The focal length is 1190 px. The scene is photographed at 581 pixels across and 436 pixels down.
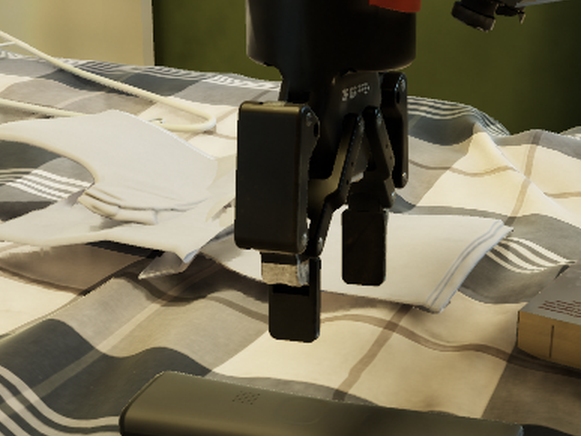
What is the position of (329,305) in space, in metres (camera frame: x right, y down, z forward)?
(0.024, 0.054, 0.728)

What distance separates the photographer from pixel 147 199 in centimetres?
77.6

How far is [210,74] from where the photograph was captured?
124.6 centimetres

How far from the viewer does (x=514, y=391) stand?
62.0 cm

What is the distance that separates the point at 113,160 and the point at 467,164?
314mm

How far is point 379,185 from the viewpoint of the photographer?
567 millimetres

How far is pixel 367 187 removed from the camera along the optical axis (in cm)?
57.1

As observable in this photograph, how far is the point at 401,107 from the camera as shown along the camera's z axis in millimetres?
581

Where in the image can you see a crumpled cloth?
[158, 187]

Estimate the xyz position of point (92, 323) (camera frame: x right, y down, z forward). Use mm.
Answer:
(-111, 60, 694)

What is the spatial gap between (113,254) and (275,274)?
36.5 centimetres

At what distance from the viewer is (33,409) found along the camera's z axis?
0.616 m

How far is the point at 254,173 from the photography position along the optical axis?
47.1 centimetres

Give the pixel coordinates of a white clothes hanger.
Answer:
(198, 113)

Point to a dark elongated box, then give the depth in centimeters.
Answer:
[359, 427], 54.9 centimeters

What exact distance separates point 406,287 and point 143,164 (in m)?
0.223
